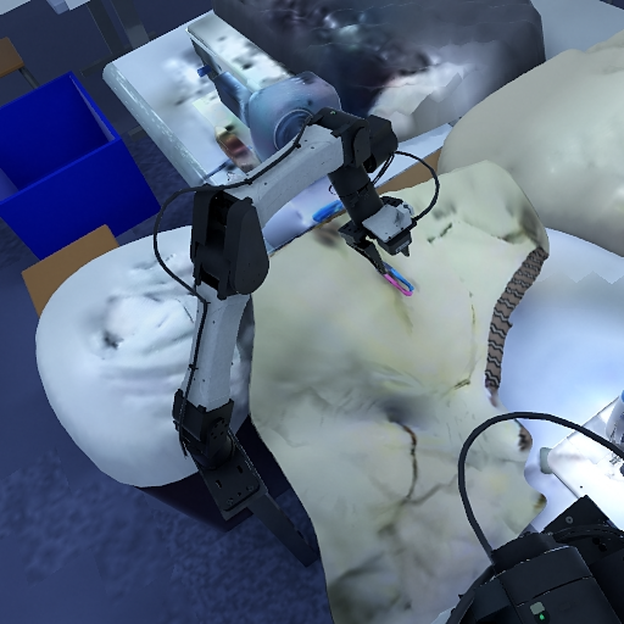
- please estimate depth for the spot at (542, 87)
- 116.2 cm
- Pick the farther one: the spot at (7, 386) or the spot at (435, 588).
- The spot at (7, 386)
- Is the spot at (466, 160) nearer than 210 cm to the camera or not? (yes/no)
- Yes
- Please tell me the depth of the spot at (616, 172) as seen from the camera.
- 103.5 cm
